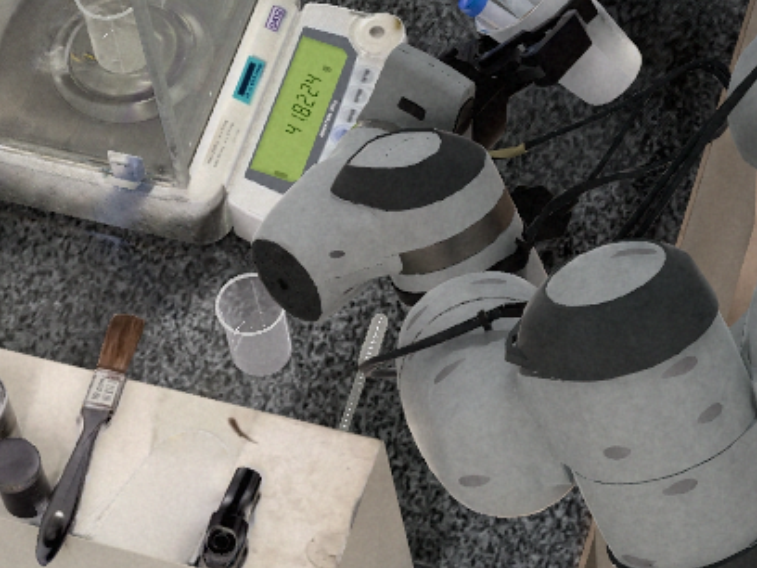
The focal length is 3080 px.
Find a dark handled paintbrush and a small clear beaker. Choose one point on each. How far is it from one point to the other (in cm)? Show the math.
Dark handled paintbrush: pixel (101, 387), depth ~ 201.7 cm
Small clear beaker: pixel (253, 336), depth ~ 223.3 cm
Gap in the image plane ~ 11.0 cm
Depth gap = 223.3 - 201.7 = 21.6 cm
Distance = sqrt(gap in the image plane**2 + depth gap**2) = sqrt(11.0**2 + 21.6**2) = 24.2 cm
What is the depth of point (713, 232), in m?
2.925
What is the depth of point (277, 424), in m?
1.995
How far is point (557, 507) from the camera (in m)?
2.197
